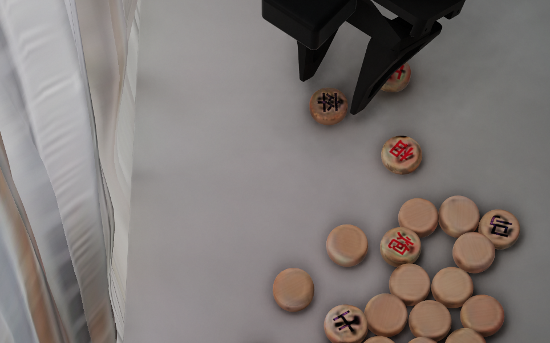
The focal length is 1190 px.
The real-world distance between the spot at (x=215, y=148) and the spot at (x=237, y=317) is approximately 12.6 cm.
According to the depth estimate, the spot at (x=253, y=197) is 80.2 cm from the camera.
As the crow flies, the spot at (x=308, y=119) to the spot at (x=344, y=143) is 3.1 cm.
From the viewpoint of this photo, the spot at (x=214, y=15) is 87.5 cm away.
